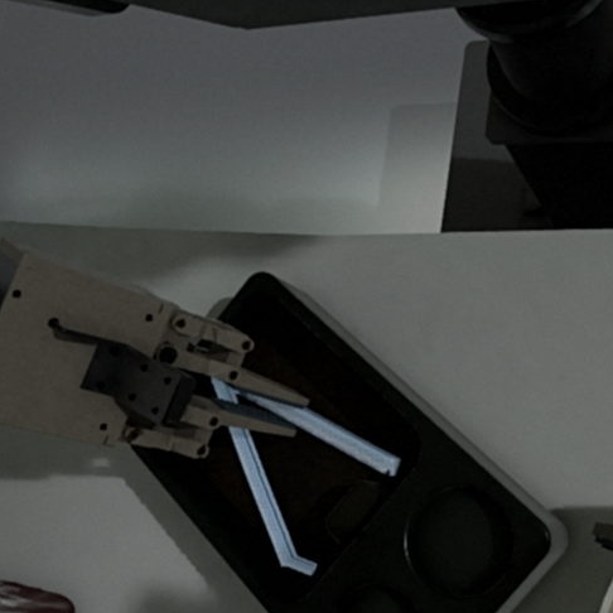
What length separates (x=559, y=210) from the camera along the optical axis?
919 mm

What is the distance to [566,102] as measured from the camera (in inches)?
27.26

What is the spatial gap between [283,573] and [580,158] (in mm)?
479

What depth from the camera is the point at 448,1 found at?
17.79 inches

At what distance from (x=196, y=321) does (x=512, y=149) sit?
44.3 centimetres

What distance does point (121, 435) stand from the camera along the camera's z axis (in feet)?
1.470

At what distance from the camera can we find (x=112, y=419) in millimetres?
433

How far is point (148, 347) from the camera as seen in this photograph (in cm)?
43.3

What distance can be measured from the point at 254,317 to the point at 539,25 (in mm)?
277

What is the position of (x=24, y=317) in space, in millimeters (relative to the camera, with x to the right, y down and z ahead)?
(-131, 6, 395)

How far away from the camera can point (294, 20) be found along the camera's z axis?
50.3 centimetres

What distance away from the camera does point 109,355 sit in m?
0.420

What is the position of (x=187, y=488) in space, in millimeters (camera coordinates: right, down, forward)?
(-76, 118, 538)

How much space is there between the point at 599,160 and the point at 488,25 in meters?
0.245

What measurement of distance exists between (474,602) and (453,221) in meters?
0.816

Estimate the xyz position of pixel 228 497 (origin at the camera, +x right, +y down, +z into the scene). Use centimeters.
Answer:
(-5.2, 13.1, 56.7)

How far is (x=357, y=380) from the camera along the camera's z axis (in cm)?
54.4
